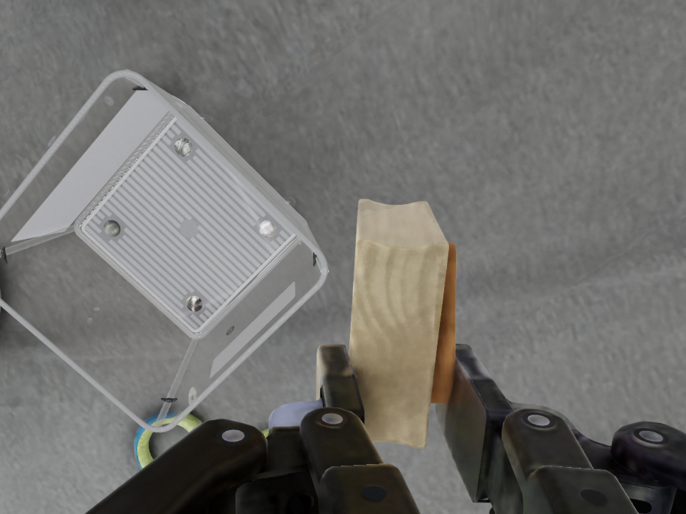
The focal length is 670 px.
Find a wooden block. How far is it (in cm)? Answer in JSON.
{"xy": [390, 246], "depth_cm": 14.4}
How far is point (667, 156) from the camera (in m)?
0.286
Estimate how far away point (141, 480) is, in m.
0.104
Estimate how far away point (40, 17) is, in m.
0.289
